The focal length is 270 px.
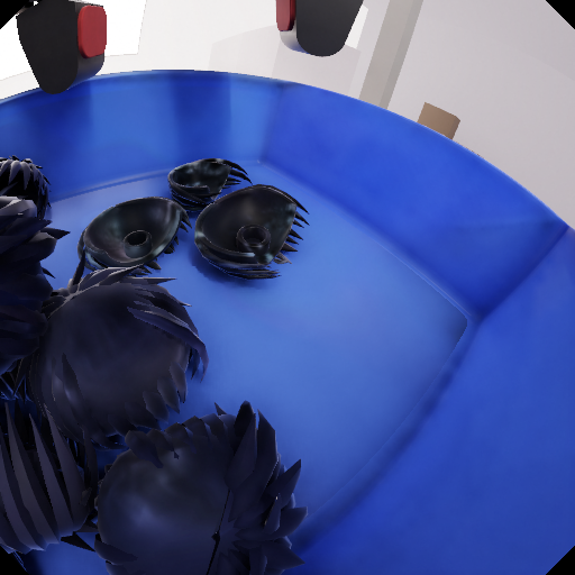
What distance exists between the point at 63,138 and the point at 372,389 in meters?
0.246

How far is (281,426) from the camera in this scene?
0.081 m

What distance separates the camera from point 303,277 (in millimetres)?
138

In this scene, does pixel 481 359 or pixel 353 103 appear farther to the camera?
pixel 353 103

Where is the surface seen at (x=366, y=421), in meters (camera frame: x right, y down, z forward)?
(0.030, 0.050, 0.088)

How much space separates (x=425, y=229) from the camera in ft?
0.521

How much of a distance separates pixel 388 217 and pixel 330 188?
5.5 cm

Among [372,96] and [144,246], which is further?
[372,96]

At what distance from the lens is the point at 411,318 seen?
134mm

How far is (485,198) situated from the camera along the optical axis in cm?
12.1

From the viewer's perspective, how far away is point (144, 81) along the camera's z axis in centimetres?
13.4

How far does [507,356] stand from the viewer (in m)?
0.067

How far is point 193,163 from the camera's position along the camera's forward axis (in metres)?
0.171

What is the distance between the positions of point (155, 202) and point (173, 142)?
0.305 ft

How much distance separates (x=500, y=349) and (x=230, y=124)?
249mm

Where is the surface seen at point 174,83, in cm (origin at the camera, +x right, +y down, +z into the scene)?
(-8.7, -15.7, 15.0)

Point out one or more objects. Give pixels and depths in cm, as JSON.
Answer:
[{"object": "black back shell", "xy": [199, 174], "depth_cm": 17.7}]

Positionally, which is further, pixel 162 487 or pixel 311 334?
pixel 311 334
